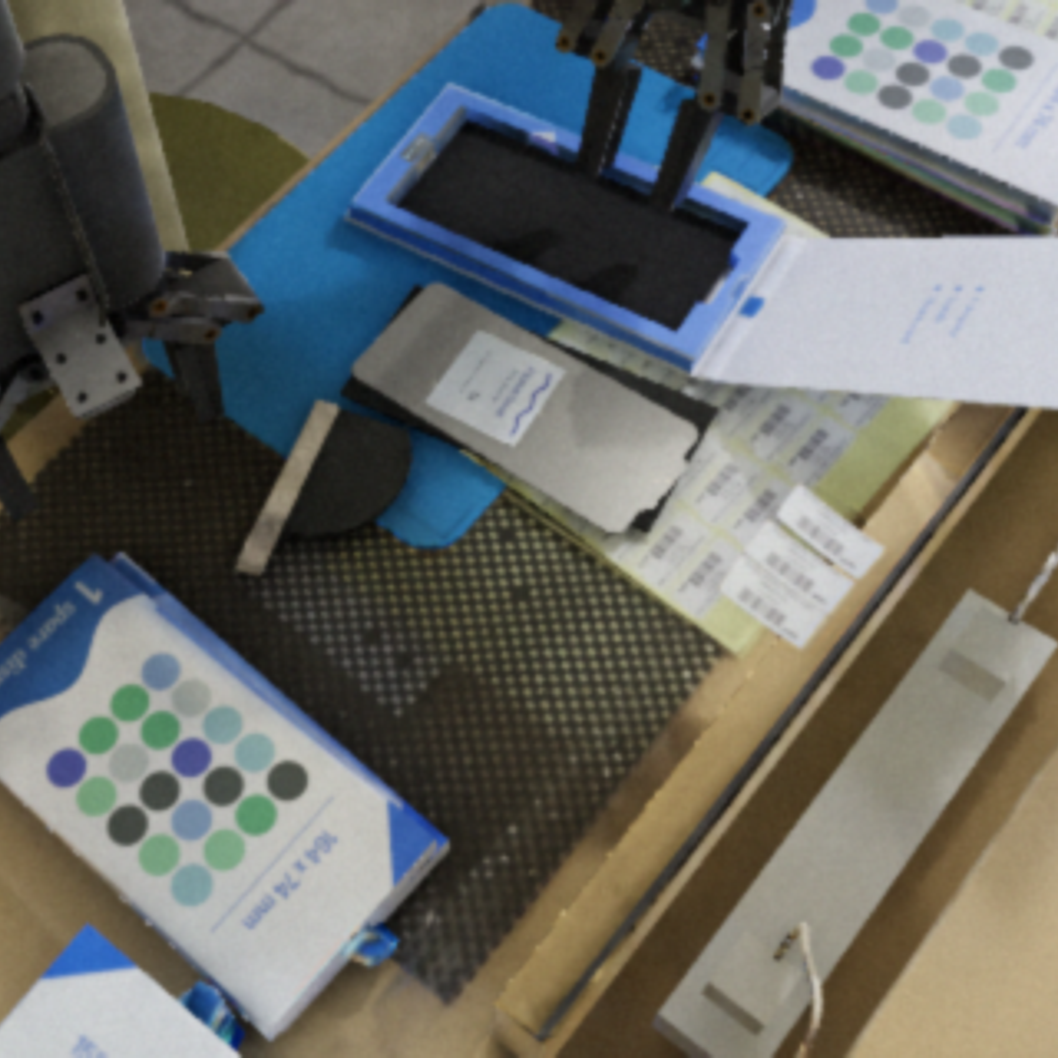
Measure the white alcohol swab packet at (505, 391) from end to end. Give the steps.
Physical size ≈ 5.0 cm
Endpoints: (452, 365), (538, 408)
Size in pixels = sqrt((538 - 452)^2 + (408 - 365)^2) = 96 px
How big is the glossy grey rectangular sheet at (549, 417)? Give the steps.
Physical size ≈ 16.7 cm
Endpoints: (393, 324), (668, 489)
Size in pixels = sqrt((668 - 393)^2 + (489 - 324)^2) = 321 px
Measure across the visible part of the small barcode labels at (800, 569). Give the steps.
Physical size ≈ 4.3 cm
Endpoints: (755, 535), (839, 599)
Size in pixels = sqrt((839 - 755)^2 + (599 - 535)^2) = 106 px
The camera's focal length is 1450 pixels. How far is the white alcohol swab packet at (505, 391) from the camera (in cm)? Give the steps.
Distance = focal length * physical size / size in pixels = 1450 * 5.0 / 96 = 75.5 cm
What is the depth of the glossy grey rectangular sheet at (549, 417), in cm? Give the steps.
Distance = focal length * physical size / size in pixels = 1450 * 16.7 / 321 = 75.4 cm
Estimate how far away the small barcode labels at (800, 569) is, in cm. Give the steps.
Distance = focal length * physical size / size in pixels = 1450 * 4.3 / 106 = 58.8 cm
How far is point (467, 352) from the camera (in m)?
0.739
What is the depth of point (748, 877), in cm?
73.0
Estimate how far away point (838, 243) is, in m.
0.736
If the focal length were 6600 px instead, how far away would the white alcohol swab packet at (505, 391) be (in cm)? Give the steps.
Distance = focal length * physical size / size in pixels = 6600 * 5.0 / 96 = 343.8 cm
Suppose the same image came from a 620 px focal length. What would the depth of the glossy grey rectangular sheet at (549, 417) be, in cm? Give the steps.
Distance = focal length * physical size / size in pixels = 620 * 16.7 / 321 = 32.3 cm
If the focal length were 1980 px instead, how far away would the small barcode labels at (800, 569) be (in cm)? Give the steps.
Distance = focal length * physical size / size in pixels = 1980 * 4.3 / 106 = 80.3 cm
